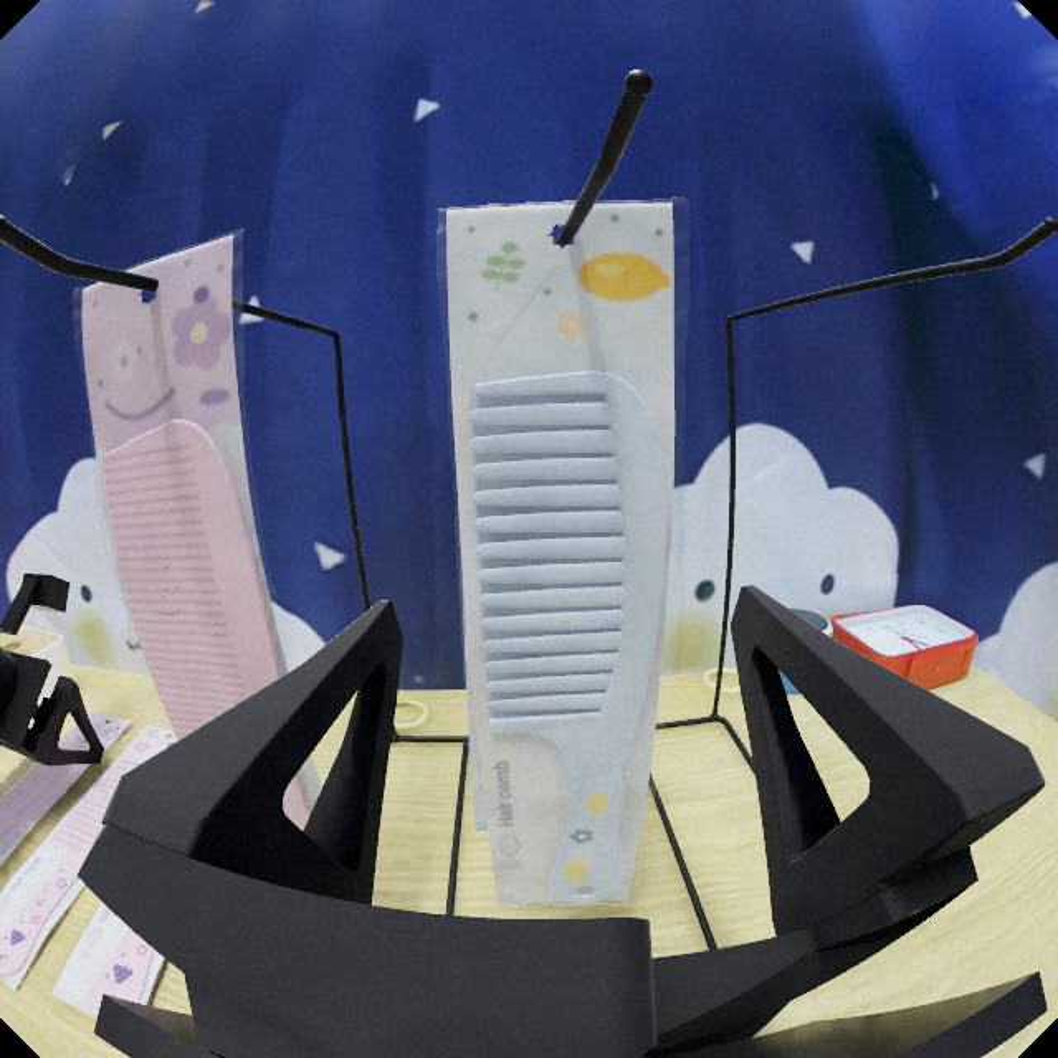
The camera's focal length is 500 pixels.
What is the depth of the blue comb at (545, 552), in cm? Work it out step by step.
Physical size ≈ 6.1 cm
Edge pixels: (456, 552), (680, 552)
Apparent size = 680 - 456 = 224 px
Distance = focal length × physical size / apparent size = 500 × 6.1 / 224 = 13.6 cm
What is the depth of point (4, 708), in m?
0.18
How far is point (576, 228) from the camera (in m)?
0.10
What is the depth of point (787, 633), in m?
0.08
